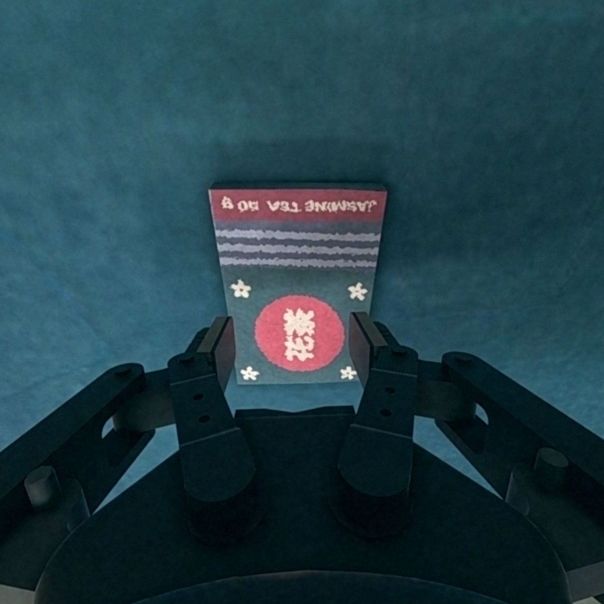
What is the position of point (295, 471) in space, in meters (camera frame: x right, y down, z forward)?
(-0.002, 0.034, 0.068)

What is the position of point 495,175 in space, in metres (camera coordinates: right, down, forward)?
(0.112, -0.073, 0.195)

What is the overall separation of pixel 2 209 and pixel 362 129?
21.3cm

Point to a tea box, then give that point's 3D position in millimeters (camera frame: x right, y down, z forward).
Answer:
[328, 273], at (16, -18, 205)

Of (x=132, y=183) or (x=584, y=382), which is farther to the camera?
(x=584, y=382)

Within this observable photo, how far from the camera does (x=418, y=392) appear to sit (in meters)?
0.108

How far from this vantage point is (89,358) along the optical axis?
0.254m

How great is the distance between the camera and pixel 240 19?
149mm

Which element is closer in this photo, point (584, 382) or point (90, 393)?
point (90, 393)

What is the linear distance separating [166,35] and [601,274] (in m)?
0.301

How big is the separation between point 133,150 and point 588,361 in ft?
1.200

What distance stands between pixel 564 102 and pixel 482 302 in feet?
0.409

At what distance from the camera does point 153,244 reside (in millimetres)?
206

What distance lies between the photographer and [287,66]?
160mm

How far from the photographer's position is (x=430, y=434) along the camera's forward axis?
0.325 m

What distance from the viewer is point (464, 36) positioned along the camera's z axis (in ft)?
0.518

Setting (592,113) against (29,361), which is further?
(29,361)

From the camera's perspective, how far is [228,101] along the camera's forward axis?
167mm
